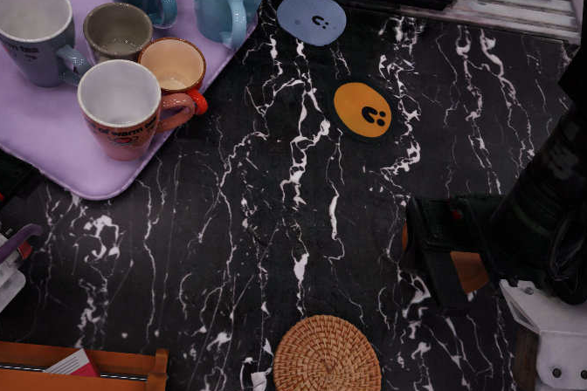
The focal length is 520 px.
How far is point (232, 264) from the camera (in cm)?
49.3
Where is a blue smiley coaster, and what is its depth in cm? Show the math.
Location: (304, 9)
Edges: (281, 3), (341, 33)
Apparent size = √((341 − 281)² + (33 − 3)²) = 67 px
Actual size ≈ 8.4 cm
Distance from the camera = focal length × actual size / apparent size = 520 × 8.4 / 67 = 65.2 cm
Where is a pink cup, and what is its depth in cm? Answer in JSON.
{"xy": [112, 117], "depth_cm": 51.6}
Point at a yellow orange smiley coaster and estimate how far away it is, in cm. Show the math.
Location: (366, 115)
Edges: (329, 88), (393, 131)
Apparent size = √((393 − 329)² + (131 − 88)²) = 77 px
Actual size ≈ 8.9 cm
Distance from the camera = focal length × actual size / apparent size = 520 × 8.9 / 77 = 60.1 cm
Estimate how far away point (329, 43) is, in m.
0.64
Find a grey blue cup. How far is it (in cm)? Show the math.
Location: (44, 59)
Edges: (3, 48), (74, 25)
Apparent size = √((74 − 3)² + (48 − 25)²) = 75 px
Actual size ≈ 6.5 cm
Distance from the camera = focal length × actual size / apparent size = 520 × 6.5 / 75 = 45.1 cm
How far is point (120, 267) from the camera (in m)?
0.47
